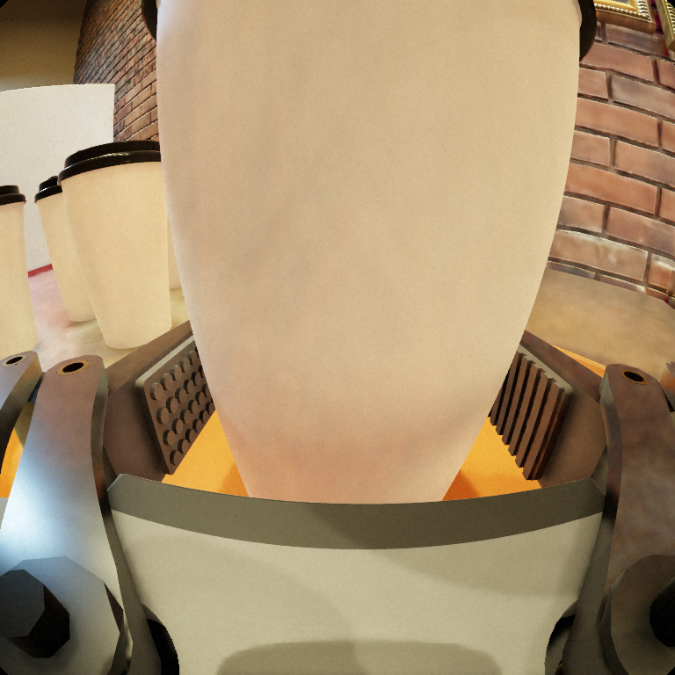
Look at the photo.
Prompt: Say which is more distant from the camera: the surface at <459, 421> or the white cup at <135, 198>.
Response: The white cup at <135, 198> is deeper.

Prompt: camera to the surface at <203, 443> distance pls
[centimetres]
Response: I'd estimate 12.6 cm.

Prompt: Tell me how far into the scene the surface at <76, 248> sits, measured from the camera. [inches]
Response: It's roughly 6.7 in from the lens.

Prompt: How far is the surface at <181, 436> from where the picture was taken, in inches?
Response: Approximately 2.4 in.

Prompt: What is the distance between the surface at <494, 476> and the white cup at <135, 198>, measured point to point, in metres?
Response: Best guess: 0.247 m.

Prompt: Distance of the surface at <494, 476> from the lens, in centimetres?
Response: About 10.9 cm from the camera.

